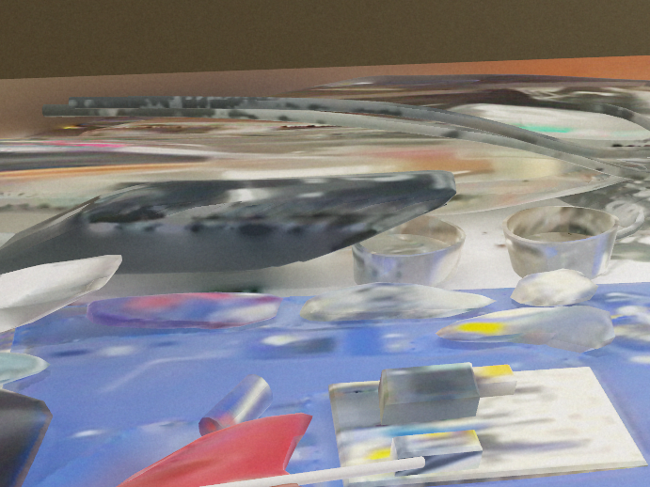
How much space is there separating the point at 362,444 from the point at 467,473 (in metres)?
0.058

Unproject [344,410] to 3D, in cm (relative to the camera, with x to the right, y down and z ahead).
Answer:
(1.1, 9.2, 56.4)

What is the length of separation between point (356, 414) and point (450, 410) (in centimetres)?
5.1

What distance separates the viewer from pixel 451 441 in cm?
51.3

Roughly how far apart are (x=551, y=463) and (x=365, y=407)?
0.107 m

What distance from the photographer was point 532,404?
0.564 meters

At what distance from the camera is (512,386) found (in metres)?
0.572

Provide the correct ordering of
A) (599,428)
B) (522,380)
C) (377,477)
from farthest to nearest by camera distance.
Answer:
(522,380)
(599,428)
(377,477)

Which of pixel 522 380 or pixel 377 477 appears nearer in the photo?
pixel 377 477

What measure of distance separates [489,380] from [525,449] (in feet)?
0.179

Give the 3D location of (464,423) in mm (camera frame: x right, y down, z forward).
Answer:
(75, 97, 549)

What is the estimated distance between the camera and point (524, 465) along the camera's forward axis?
20.22 inches

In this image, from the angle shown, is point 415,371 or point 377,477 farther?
point 415,371

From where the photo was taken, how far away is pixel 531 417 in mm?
552

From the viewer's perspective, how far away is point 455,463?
51.0 cm

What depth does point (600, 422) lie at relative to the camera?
21.52 inches

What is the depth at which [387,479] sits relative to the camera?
506 mm
